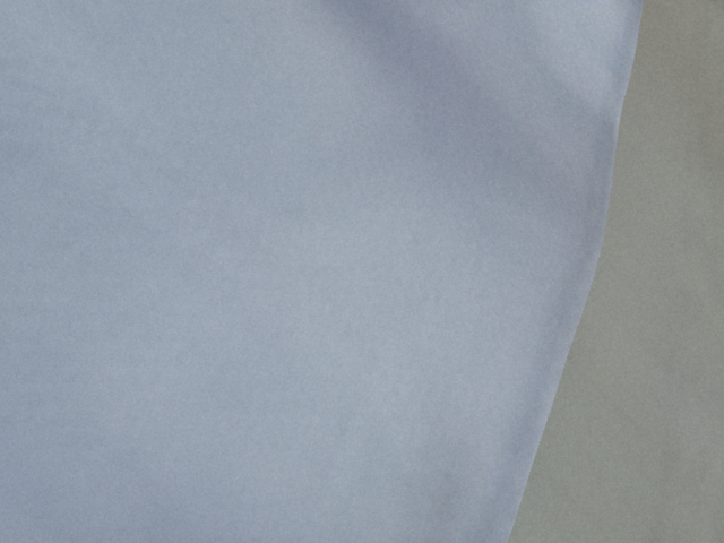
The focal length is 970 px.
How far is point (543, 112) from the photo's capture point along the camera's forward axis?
21.4cm

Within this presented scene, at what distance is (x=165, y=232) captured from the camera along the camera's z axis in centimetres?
13.2

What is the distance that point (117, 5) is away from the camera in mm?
137

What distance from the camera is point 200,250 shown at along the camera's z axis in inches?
5.32

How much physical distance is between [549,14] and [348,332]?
0.397 ft

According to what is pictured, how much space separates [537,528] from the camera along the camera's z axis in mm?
345

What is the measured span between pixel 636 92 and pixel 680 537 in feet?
0.65

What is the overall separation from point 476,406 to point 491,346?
0.040ft

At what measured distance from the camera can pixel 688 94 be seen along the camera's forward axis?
0.48 meters

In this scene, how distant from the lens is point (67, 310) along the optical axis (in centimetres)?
12.2

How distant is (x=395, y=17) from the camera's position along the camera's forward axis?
0.604 feet

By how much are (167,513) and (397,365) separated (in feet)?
0.15

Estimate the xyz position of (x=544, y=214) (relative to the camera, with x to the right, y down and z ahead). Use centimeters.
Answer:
(3.7, -1.2, 19.7)

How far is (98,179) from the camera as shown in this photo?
127mm

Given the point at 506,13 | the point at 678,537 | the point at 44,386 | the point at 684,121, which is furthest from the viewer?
the point at 684,121

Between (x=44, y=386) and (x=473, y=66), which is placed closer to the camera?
(x=44, y=386)

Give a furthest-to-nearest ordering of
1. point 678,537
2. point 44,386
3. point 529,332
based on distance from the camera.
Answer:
1. point 678,537
2. point 529,332
3. point 44,386

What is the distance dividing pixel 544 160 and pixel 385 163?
0.05 meters

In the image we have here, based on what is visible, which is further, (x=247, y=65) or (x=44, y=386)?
(x=247, y=65)

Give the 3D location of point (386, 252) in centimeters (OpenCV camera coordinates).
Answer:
(0.4, -0.3, 16.1)

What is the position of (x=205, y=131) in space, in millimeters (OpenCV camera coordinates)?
(-23, -20, 141)

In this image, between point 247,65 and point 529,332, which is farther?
point 529,332

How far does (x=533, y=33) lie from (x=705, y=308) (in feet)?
0.84
